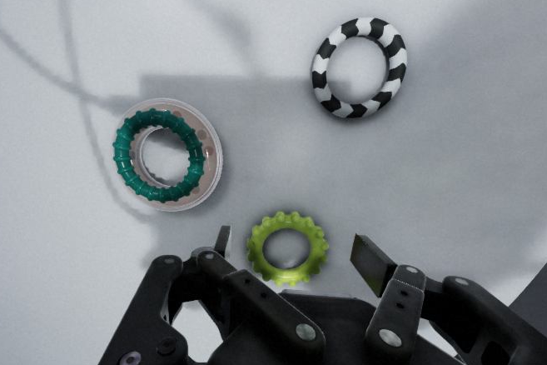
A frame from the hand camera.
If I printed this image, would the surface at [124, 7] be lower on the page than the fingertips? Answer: no
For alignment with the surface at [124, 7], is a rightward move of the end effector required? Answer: no
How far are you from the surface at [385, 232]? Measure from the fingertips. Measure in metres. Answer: 0.087 metres
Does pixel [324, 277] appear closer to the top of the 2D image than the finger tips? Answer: no
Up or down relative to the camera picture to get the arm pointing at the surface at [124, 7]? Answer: up
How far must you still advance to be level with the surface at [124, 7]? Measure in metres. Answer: 0.026 metres
